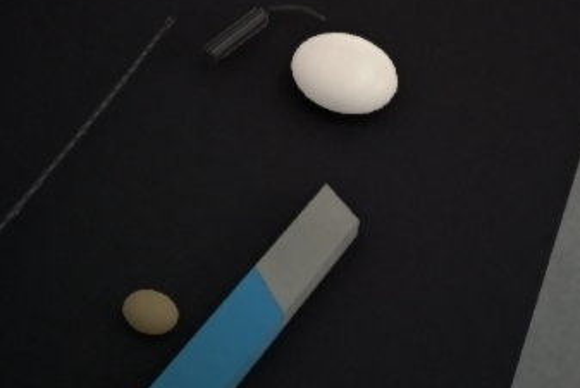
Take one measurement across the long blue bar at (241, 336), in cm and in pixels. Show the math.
Physical span ≈ 2.9 cm
Endpoints: (213, 312), (261, 353)
Apparent span = sqrt((261 - 213)^2 + (353 - 312)^2) = 63 px
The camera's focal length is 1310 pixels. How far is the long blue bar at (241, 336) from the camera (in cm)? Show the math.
Distance from the camera = focal length * physical span / apparent span = 1310 * 2.9 / 63 = 60.3 cm
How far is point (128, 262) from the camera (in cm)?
62.3
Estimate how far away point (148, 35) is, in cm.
69.1
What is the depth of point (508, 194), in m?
0.66
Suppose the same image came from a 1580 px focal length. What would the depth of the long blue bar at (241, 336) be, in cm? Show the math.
Distance from the camera = focal length * physical span / apparent span = 1580 * 2.9 / 63 = 72.7 cm
